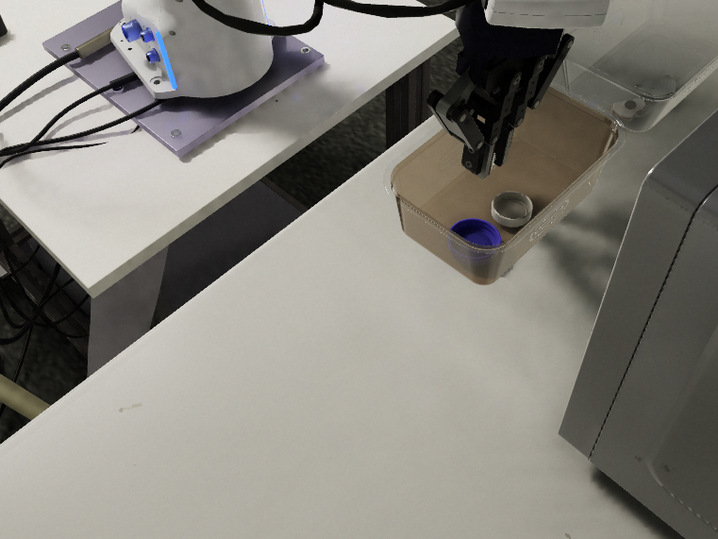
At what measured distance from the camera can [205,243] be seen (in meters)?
1.561

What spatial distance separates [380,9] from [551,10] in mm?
95

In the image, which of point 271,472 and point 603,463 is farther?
point 271,472

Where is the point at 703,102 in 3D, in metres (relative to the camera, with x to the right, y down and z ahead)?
(0.295, -0.143, 0.726)

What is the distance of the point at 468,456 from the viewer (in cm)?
53.9

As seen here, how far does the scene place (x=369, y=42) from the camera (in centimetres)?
107.6

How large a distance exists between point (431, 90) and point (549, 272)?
4.997 ft

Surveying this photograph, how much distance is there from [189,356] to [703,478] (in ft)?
1.099

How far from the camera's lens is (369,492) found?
52.7 cm

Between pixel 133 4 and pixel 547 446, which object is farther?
pixel 133 4

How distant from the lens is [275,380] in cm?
57.6

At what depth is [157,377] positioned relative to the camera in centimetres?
58.1

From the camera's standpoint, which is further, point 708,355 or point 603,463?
point 603,463

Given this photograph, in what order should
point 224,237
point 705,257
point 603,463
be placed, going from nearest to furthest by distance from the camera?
1. point 705,257
2. point 603,463
3. point 224,237

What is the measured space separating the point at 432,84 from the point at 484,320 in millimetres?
1575

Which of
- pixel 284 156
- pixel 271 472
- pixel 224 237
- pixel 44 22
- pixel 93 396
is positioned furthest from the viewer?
pixel 224 237

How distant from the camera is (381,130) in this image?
1.998 m

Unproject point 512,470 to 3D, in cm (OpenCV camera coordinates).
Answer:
(9.5, 12.5, 53.2)

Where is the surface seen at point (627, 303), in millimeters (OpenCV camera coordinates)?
(123, 15, 391)

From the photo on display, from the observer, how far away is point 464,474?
0.532m

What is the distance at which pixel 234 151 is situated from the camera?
96.6 cm

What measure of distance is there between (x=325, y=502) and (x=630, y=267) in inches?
9.86

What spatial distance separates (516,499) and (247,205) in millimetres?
1166
